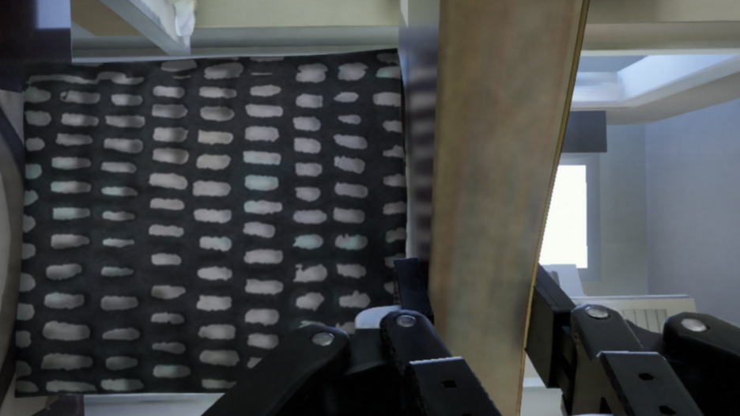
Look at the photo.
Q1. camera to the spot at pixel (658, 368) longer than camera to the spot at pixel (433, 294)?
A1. no

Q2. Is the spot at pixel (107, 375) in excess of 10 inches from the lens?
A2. no

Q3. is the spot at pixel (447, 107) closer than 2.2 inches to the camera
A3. no

